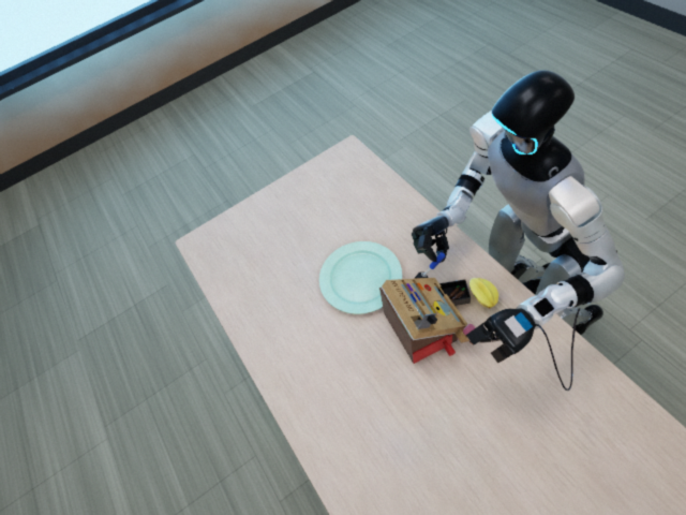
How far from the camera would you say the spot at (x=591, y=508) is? approximately 0.94 metres
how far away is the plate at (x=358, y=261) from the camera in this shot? approximately 1.37 metres
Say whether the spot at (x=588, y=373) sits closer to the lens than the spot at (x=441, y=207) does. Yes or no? yes
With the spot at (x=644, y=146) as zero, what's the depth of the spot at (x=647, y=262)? approximately -0.34 metres
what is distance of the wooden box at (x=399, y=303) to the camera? approximately 1.08 metres
